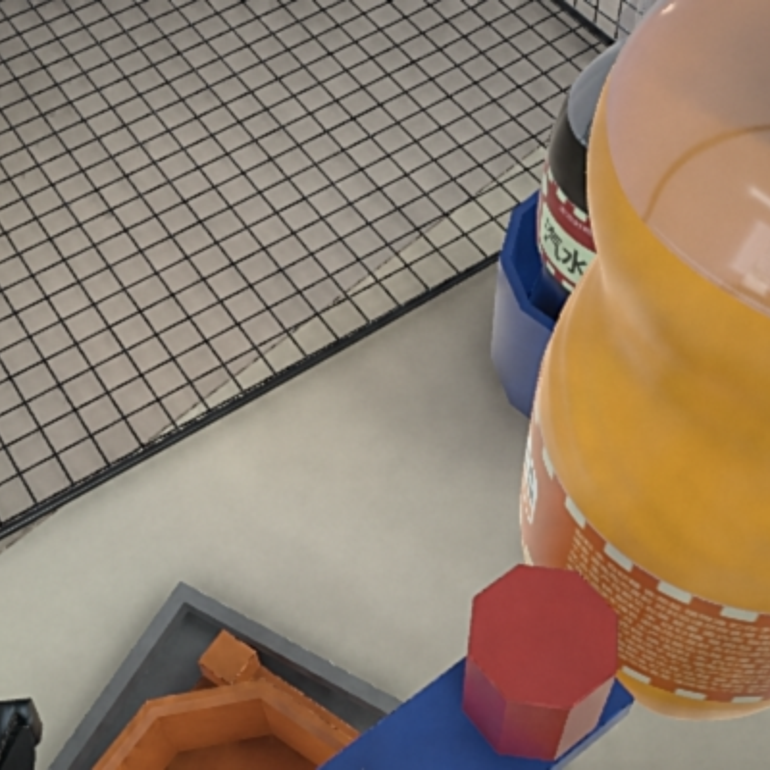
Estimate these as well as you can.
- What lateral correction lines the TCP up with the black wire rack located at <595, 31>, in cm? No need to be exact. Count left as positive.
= -8
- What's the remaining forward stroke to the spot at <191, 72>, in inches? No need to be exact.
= 15
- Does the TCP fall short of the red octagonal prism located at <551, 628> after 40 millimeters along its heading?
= no
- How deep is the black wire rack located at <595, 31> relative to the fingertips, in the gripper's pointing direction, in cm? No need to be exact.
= 39
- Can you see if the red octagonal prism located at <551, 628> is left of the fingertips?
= no
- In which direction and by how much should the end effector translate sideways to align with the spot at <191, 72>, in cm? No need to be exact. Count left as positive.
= 8
